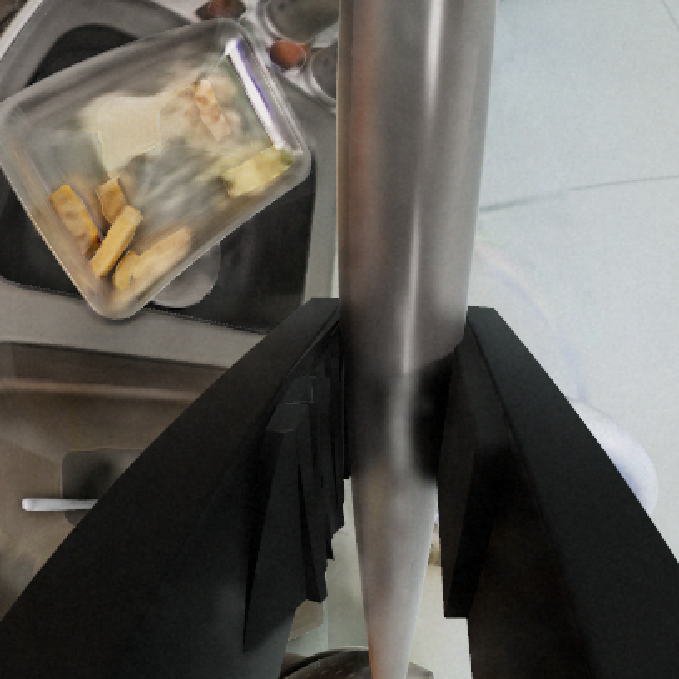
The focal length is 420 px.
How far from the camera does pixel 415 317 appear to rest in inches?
1.94

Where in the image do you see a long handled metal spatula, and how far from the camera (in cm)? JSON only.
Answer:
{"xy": [418, 295], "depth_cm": 4.8}

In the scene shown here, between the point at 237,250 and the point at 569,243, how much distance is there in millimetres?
460

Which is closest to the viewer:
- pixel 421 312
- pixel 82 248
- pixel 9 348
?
pixel 421 312

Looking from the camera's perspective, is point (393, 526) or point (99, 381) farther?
point (99, 381)

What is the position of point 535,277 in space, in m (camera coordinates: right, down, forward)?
(0.196, -0.068, 0.388)

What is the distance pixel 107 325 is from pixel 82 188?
5.47 inches

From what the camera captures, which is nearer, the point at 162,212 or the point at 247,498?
the point at 247,498

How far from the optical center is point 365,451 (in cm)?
6.3

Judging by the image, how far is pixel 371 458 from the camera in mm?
62

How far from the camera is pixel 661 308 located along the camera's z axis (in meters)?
0.294

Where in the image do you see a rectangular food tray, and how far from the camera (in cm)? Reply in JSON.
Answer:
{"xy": [67, 112], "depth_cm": 31.9}

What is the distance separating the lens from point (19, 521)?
0.344 m

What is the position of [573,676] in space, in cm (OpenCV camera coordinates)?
(1.1, 1.6, 1.3)

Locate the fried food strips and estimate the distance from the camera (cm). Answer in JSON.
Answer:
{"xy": [113, 197], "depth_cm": 36.1}

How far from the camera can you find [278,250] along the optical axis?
0.582 m

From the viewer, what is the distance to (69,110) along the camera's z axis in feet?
1.050

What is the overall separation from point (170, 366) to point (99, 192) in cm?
19.3

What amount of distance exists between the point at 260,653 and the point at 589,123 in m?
0.517

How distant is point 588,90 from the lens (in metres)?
0.370
